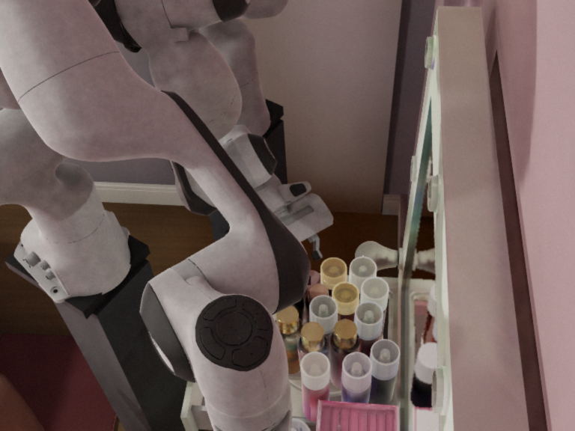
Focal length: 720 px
How far back from the lens is the spot at (x=89, y=430) in meters? Tell me briefly. 2.12 m.
How far back from the lens is the spot at (x=272, y=13) in meters? Tell me briefly. 1.25 m.
How far back from the lens is the spot at (x=11, y=366) in meters? Tell me briefly. 2.26 m.
How far back from the lens is the spot at (x=84, y=232) in meters? Tell me briefly. 1.17 m.
